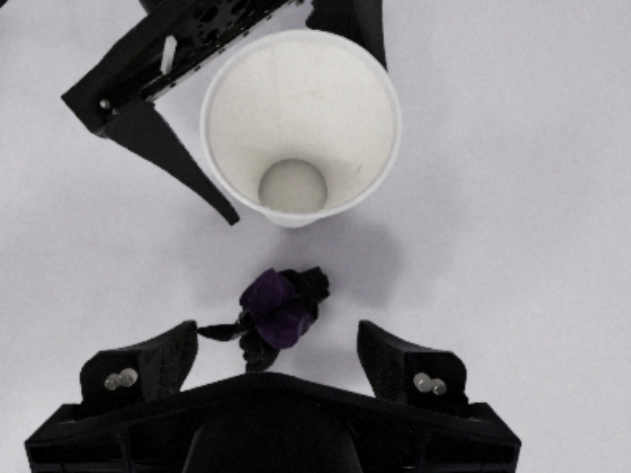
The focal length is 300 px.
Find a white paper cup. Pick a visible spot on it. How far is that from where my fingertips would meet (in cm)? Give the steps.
Where the fingertips would meet: pixel (277, 336), depth ~ 19.1 cm
White paper cup: pixel (331, 124), depth ~ 18.4 cm
Forward = object depth - fingertip depth = 18.4 - 19.1 = -0.7 cm
Right of the fingertips ~ 3.3 cm
Down from the fingertips ~ -13.1 cm
Total distance = sqrt(forward**2 + right**2 + down**2) = sqrt((-0.7)**2 + 3.3**2 + (-13.1)**2) = 13.5 cm
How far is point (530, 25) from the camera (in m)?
0.26
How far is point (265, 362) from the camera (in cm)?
19.4
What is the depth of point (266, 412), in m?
0.09
